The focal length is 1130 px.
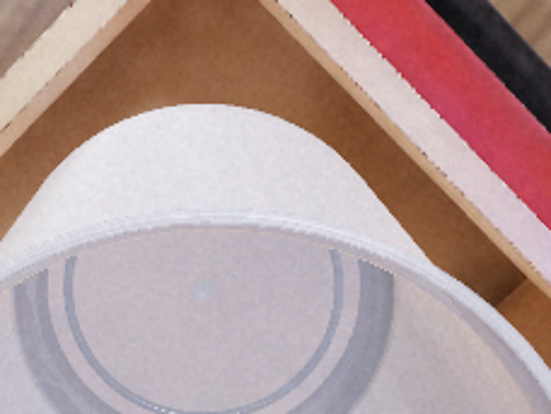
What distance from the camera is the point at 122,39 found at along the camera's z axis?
0.24 m

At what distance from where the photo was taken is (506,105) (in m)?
0.16

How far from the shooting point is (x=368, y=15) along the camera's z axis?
158 mm

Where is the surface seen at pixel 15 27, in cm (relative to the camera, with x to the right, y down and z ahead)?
(-5.6, -3.9, 24.2)

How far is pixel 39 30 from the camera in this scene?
0.24m

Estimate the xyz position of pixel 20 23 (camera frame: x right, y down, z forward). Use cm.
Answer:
(-5.5, -4.0, 24.2)

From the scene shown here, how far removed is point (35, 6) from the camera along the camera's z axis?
24.1 centimetres

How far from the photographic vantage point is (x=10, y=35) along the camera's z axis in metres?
0.24

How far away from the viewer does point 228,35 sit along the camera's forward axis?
0.24 m

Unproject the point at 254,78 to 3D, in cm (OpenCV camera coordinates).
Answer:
(-0.5, -2.8, 24.5)

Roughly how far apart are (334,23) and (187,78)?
3.55 inches

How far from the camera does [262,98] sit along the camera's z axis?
0.25 m

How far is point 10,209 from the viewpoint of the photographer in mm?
247
